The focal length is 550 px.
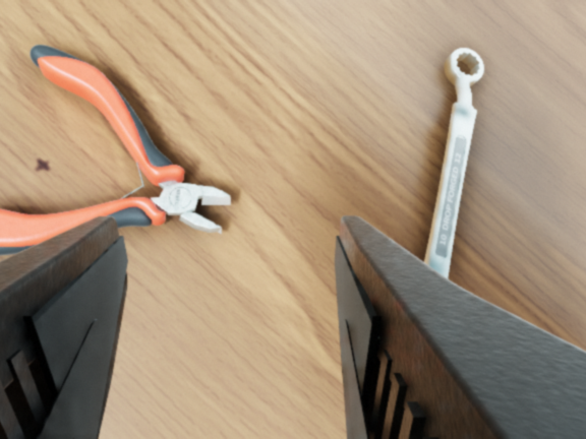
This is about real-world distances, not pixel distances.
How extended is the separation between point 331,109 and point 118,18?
109mm

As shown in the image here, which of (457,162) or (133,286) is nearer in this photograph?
(133,286)

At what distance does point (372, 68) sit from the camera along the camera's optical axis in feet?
0.91

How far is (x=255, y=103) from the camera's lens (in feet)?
0.84

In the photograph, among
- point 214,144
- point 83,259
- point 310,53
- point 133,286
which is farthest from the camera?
point 310,53

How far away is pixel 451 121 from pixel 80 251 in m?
0.22

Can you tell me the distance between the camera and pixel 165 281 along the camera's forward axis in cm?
22.7

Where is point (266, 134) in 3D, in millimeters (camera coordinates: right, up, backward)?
(-13, 40, -254)

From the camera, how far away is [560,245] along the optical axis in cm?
27.2

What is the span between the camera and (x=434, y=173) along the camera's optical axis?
0.878ft

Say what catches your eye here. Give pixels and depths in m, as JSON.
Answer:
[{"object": "silver wrench", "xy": [462, 109], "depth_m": 0.262}]

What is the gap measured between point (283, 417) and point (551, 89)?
0.720 feet

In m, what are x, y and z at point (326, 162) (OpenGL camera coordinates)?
(0.015, 0.027, -0.257)

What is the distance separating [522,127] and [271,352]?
174 millimetres

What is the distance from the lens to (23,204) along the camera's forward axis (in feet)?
0.73

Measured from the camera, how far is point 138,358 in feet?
0.71

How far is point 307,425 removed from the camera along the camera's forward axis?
0.22 metres
